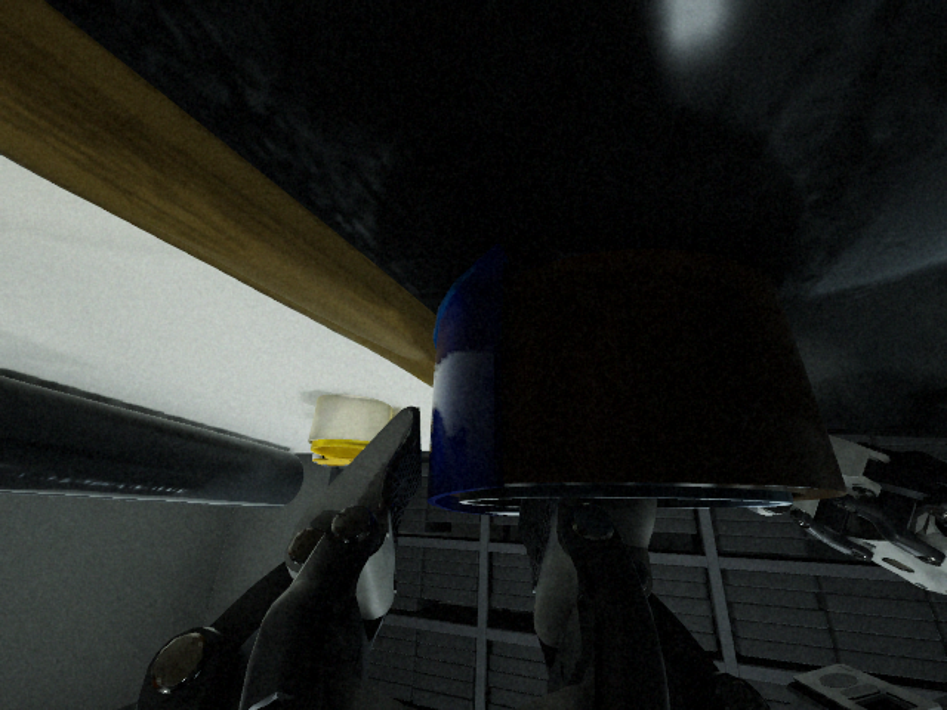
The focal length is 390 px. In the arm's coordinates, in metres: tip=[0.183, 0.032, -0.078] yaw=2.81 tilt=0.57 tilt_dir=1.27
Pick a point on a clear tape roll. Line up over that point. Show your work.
Clear tape roll: at (341, 425)
Spot straight below the gripper: (479, 358)
Gap right in the image ~ -0.133 m
Gap up in the image ~ -0.254 m
Image right, in the arm's axes = (cos(yaw), sin(yaw)) = (cos(2.81), sin(2.81)) = (-0.946, 0.326)
Image up, in the arm's axes = (-sin(yaw), cos(yaw)) = (-0.326, -0.946)
Move = gap right * image right + gap up * image up = -0.133 * (-0.946, 0.326) + (-0.254) * (-0.326, -0.946) = (0.209, 0.197) m
Target = tip + move = (0.183, 0.032) + (0.209, 0.197) = (0.392, 0.229) m
Distance to move = sqrt(0.209**2 + 0.197**2) = 0.287 m
Lined up to begin with (within 0.02 m)? 0.287 >= 0.02, so no
